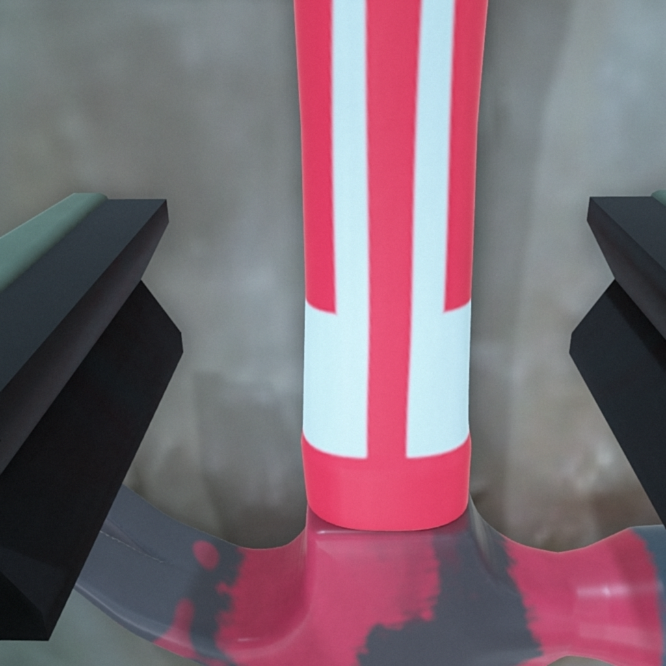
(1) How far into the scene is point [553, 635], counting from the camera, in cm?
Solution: 11.8
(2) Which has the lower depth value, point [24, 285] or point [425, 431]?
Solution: point [24, 285]
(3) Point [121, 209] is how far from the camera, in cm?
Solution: 9.0
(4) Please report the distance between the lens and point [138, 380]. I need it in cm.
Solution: 8.6
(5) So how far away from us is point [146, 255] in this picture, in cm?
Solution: 8.8
